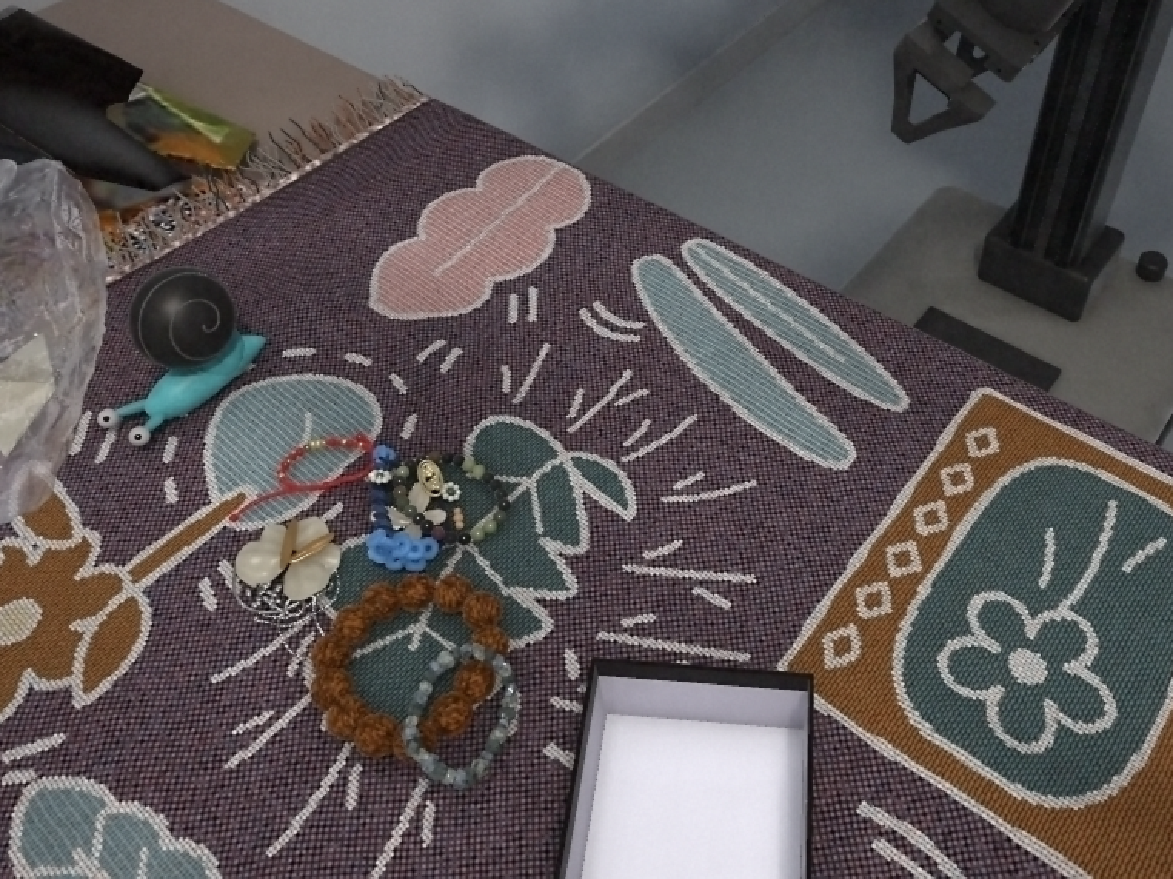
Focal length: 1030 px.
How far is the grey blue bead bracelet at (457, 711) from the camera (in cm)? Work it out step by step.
True span ~ 4.9 cm
Opposite edges: (414, 694), (506, 731)
Span in pixels = sqrt((506 - 414)**2 + (731 - 694)**2) = 99 px
Depth = focal length * true span / span in pixels = 1030 * 4.9 / 99 = 51.0 cm
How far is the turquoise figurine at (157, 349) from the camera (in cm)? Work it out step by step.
True span ~ 7.5 cm
Opposite edges: (127, 312), (201, 404)
Span in pixels = sqrt((201 - 127)**2 + (404 - 312)**2) = 118 px
Depth = focal length * true span / span in pixels = 1030 * 7.5 / 118 = 65.5 cm
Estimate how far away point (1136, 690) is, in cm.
52.0
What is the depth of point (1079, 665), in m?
0.529
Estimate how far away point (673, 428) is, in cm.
64.3
